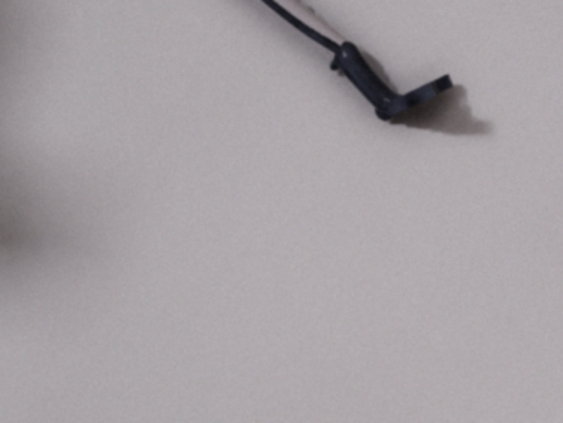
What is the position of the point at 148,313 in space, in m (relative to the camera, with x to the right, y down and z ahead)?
(-0.039, 0.030, 0.197)

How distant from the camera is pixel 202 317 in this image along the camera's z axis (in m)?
0.197

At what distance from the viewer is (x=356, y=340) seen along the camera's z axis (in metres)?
0.195

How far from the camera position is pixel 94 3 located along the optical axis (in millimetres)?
217

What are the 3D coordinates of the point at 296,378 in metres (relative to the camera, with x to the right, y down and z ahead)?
(0.004, 0.048, 0.193)

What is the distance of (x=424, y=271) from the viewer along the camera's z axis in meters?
0.198

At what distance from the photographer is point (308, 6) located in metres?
0.215

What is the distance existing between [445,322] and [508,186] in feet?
0.150

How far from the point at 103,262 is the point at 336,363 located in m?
0.076

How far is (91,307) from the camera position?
198mm

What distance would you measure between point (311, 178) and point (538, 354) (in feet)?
0.271

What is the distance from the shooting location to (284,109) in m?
0.209

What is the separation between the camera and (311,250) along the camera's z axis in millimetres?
200

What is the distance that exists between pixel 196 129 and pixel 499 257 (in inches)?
3.93

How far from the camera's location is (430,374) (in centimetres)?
19.2

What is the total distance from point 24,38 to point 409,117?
0.420 ft

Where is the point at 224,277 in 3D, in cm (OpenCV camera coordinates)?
(-1.7, 2.0, 19.9)

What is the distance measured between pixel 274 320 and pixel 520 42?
11.7 cm
